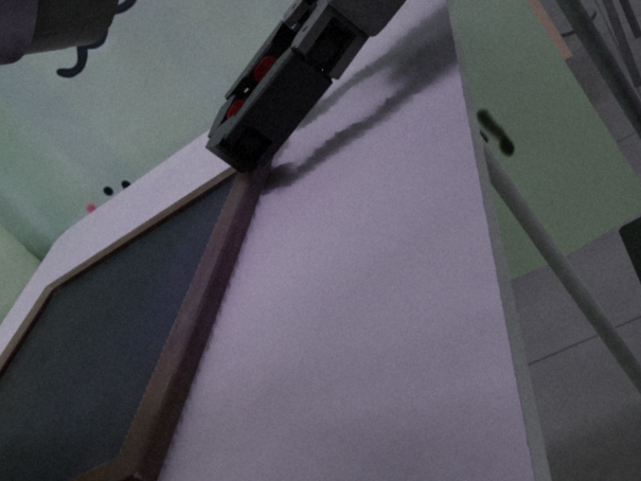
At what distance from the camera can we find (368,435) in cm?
38.5

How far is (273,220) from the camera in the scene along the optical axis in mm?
673

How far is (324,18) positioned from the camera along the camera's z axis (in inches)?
26.28

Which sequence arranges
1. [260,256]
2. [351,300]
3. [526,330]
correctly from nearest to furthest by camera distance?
[351,300] → [260,256] → [526,330]

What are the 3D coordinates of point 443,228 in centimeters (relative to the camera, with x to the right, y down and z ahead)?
(6.8, -0.7, 49.1)

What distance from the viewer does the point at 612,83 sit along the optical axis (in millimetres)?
1063

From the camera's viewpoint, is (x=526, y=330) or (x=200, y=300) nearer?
(x=200, y=300)

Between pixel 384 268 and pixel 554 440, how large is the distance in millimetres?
1001

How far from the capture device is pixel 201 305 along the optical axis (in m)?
0.588

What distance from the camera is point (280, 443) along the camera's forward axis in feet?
1.393

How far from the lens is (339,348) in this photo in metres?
0.460

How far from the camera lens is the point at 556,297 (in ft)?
5.501

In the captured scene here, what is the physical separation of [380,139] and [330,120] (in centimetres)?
12.9

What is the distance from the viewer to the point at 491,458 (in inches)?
12.91

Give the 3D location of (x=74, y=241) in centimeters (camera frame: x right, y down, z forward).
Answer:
(-30.7, 0.1, 107.5)

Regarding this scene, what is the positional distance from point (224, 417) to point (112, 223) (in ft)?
1.911

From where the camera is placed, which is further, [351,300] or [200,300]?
[200,300]

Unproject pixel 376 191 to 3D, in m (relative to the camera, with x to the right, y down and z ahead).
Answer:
(0.037, -0.033, 0.591)

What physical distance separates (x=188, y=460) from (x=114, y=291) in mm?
318

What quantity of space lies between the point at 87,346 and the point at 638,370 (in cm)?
75.2

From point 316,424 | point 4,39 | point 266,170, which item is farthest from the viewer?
point 266,170

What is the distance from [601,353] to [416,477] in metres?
1.221
